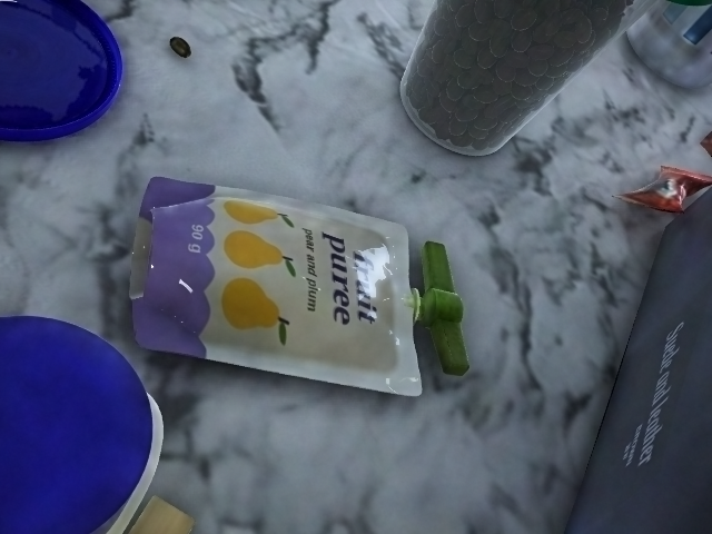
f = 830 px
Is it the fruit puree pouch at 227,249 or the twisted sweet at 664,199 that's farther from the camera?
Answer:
The twisted sweet is the farther one.
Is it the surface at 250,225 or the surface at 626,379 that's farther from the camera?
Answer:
The surface at 626,379 is the farther one.
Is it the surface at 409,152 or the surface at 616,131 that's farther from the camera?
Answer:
The surface at 616,131 is the farther one.
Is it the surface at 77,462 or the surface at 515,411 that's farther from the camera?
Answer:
The surface at 515,411 is the farther one.
